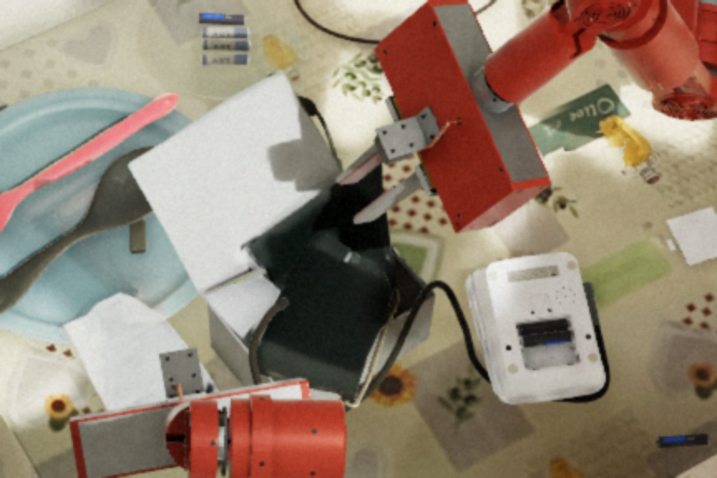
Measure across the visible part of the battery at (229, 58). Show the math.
True span ≈ 4.5 cm
Endpoints: (201, 60), (250, 58)
Span in pixels = sqrt((250 - 201)^2 + (60 - 58)^2) = 49 px
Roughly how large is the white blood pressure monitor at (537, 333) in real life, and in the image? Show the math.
True span ≈ 12.3 cm
Endpoints: (523, 257), (550, 399)
Span in pixels = sqrt((550 - 523)^2 + (399 - 257)^2) = 145 px
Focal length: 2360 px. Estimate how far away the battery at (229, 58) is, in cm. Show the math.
Depth = focal length * true span / span in pixels = 2360 * 4.5 / 49 = 216.7 cm
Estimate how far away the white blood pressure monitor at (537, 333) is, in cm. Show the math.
Depth = focal length * true span / span in pixels = 2360 * 12.3 / 145 = 200.2 cm
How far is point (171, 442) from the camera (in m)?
1.491
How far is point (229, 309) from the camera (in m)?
1.933
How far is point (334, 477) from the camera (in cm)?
144.9
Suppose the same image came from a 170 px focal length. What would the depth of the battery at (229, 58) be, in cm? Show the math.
Depth = focal length * true span / span in pixels = 170 * 4.5 / 49 = 15.6 cm
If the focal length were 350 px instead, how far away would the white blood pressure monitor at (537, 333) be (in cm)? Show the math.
Depth = focal length * true span / span in pixels = 350 * 12.3 / 145 = 29.7 cm
